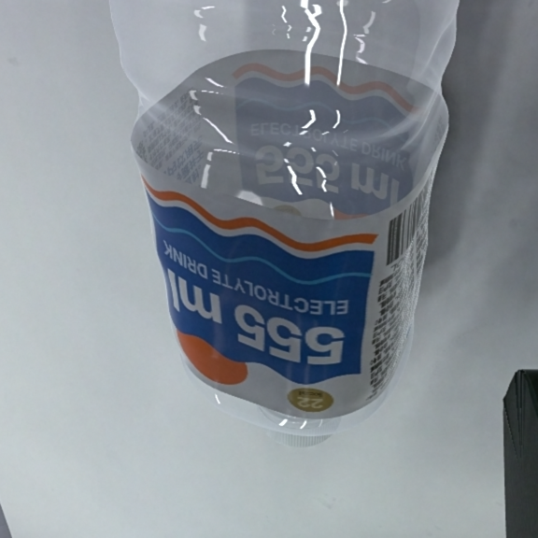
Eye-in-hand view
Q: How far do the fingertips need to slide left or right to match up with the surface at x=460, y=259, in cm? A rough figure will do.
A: Best guess: 6 centimetres to the right.
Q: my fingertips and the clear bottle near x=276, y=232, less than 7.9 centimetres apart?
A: Yes
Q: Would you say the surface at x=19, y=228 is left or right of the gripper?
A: Left, I think.
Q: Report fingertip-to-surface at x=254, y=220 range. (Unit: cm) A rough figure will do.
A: The gap is 4 centimetres.
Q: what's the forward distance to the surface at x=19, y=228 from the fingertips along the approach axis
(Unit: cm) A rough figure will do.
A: Still 17 centimetres.
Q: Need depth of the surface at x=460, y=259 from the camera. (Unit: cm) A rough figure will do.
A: About 21 centimetres.
